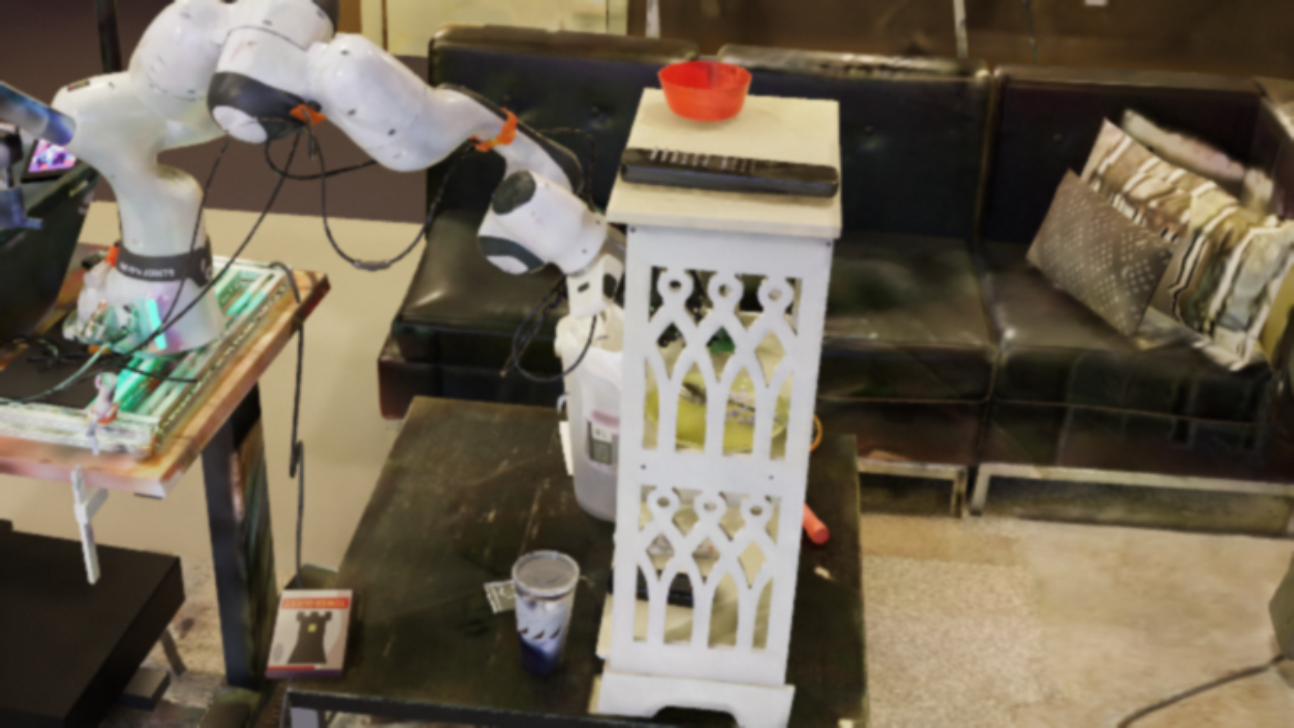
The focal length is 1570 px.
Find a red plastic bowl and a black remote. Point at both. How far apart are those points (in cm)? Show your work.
Red plastic bowl: pixel (683, 80), depth ≈ 207.7 cm
Black remote: pixel (715, 167), depth ≈ 181.5 cm
Gap in the image plane ≈ 15.2 cm
Depth gap = 207.7 - 181.5 = 26.2 cm
Total distance = sqrt(gap in the image plane^2 + depth gap^2) = sqrt(15.2^2 + 26.2^2) = 30.3 cm
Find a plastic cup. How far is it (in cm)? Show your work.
Pixel: (546, 614)
Edge pixels: (545, 551), (545, 673)
Apparent span = 673 - 551 = 122 px
Physical span ≈ 17.2 cm
Depth = focal length * physical span / apparent span = 1570 * 17.2 / 122 = 221.3 cm
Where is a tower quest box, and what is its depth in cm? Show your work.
Pixel: (305, 624)
Edge pixels: (272, 633), (348, 633)
Apparent span = 348 - 272 = 76 px
Physical span ≈ 10.6 cm
Depth = focal length * physical span / apparent span = 1570 * 10.6 / 76 = 219.0 cm
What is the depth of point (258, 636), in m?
2.483
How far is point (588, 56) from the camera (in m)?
3.457
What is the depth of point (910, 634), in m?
2.925
